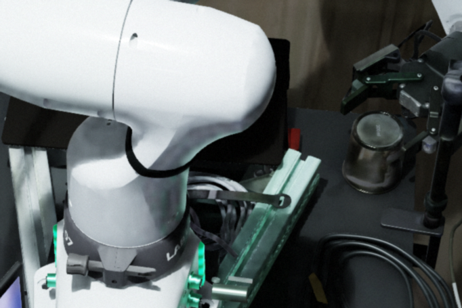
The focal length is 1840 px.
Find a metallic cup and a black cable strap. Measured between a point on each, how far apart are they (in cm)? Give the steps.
Metallic cup: at (381, 169), depth: about 201.5 cm
Black cable strap: at (244, 198), depth: about 195.6 cm
Difference in the image plane: about 15.0 cm
Depth difference = 201.5 - 195.6 = 5.9 cm
Distance = sqrt(difference in the image plane^2 + depth difference^2) = sqrt(15.0^2 + 5.9^2) = 16.1 cm
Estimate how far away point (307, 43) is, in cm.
251.6
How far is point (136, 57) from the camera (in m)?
1.530
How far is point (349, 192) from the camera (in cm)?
204.1
